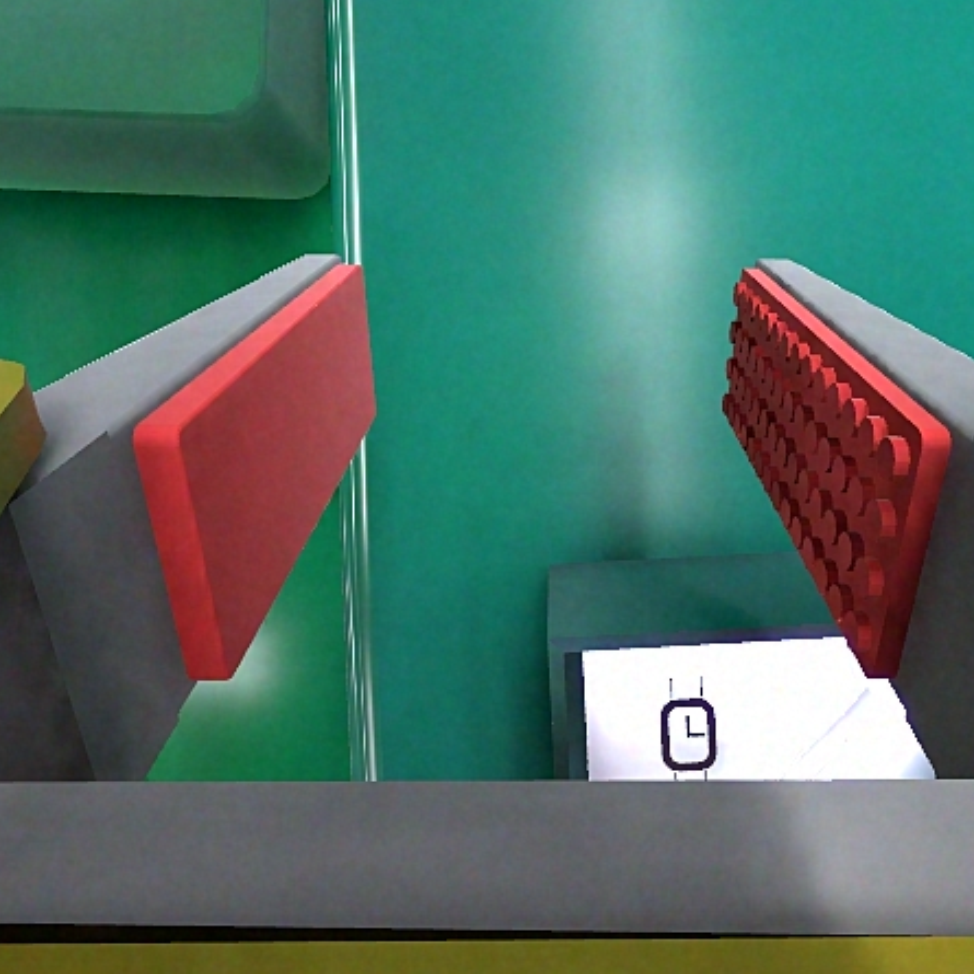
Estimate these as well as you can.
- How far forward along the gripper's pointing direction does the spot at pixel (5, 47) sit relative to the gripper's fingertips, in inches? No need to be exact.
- 3 in
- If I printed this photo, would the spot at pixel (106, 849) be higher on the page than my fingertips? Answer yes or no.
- No
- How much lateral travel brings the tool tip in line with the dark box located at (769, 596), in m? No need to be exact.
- Right 0.04 m
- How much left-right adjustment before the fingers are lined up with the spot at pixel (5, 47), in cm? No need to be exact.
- Left 10 cm
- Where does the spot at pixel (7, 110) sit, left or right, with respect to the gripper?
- Left
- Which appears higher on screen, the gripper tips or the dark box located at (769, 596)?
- The gripper tips
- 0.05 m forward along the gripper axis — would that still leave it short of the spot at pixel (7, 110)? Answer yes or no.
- Yes
